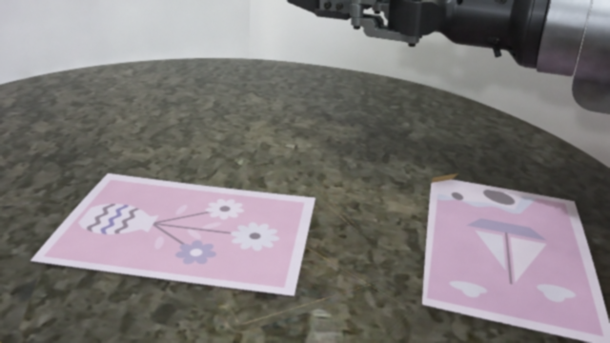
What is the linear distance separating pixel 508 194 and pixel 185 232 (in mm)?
294

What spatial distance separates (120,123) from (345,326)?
367mm

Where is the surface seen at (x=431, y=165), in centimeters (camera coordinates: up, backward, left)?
(0.6, -56.5, -12.7)

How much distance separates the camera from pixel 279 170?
1.759ft

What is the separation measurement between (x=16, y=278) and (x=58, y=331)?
0.211 ft

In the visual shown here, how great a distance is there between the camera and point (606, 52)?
36.2 centimetres

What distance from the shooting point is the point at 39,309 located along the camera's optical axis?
1.164 ft

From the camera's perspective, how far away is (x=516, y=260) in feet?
1.399

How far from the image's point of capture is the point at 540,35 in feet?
1.233

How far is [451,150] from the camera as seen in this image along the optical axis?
0.599 metres

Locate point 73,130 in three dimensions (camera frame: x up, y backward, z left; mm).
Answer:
(43, -584, 241)

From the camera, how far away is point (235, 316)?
0.360 metres

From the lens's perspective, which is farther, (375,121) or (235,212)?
(375,121)

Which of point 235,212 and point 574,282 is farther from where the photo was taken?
point 235,212

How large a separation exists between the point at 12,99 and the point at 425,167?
18.50 inches

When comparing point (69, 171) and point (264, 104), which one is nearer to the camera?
point (69, 171)

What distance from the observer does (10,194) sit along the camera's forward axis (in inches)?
18.45
